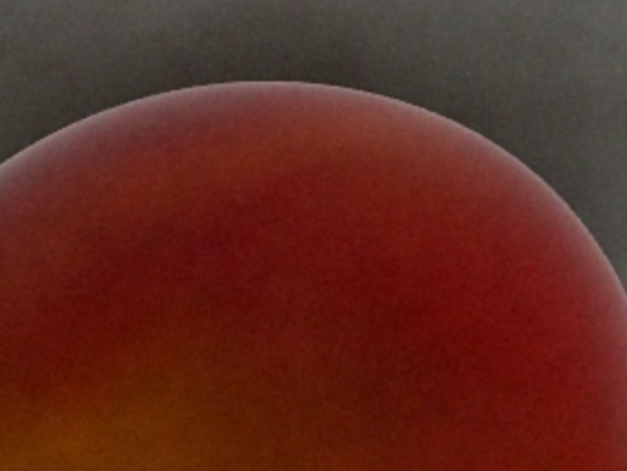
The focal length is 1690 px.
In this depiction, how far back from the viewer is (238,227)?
0.12 m

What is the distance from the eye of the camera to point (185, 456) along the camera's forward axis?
116 mm

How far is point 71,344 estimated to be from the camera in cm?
12.1

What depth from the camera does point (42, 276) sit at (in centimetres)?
12.5

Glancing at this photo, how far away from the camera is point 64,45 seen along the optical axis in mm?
168

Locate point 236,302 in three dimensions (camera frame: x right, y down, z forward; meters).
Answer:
(-0.005, 0.005, 0.119)

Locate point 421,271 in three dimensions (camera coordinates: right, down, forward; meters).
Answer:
(0.008, 0.003, 0.122)

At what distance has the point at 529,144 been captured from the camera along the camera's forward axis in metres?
0.17

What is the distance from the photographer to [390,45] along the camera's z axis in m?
0.17

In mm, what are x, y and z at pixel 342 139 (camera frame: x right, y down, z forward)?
(2, -7, 131)

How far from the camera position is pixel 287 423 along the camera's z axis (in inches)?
4.57

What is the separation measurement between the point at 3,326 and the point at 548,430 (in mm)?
40

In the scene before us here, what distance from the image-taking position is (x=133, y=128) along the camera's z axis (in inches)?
5.35
